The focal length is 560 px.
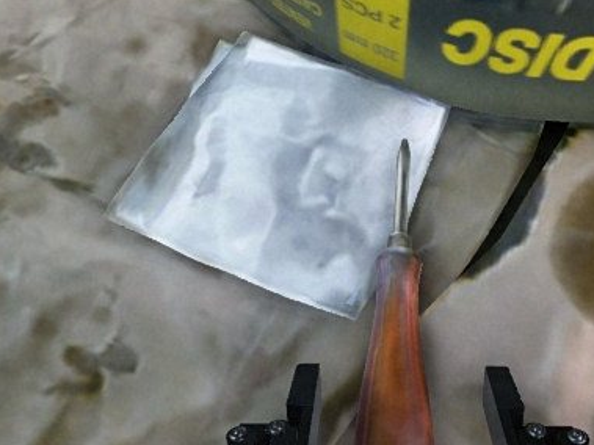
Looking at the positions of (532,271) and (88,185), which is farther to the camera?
(88,185)

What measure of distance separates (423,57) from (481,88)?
0.03m

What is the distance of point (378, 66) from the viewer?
0.745ft

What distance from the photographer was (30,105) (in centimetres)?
26.3

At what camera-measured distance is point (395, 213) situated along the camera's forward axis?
21.1cm

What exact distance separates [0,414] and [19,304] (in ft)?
0.13

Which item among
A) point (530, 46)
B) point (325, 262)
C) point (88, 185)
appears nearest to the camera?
point (530, 46)

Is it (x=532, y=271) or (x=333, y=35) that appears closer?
(x=532, y=271)

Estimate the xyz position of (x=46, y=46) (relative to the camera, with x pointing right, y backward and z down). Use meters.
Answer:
(-0.112, -0.276, -0.080)

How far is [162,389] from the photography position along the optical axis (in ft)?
0.69

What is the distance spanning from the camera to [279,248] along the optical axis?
0.702 feet

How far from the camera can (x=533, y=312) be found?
0.19 m

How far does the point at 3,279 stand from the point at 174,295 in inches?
2.65

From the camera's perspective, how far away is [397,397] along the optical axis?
177 millimetres

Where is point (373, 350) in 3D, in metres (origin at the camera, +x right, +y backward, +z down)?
(0.026, -0.189, 0.043)

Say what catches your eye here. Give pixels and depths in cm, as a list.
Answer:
- white square sheet [267,127]: 23.2 cm

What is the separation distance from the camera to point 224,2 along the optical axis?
27.1 cm

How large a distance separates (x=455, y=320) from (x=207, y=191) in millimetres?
104
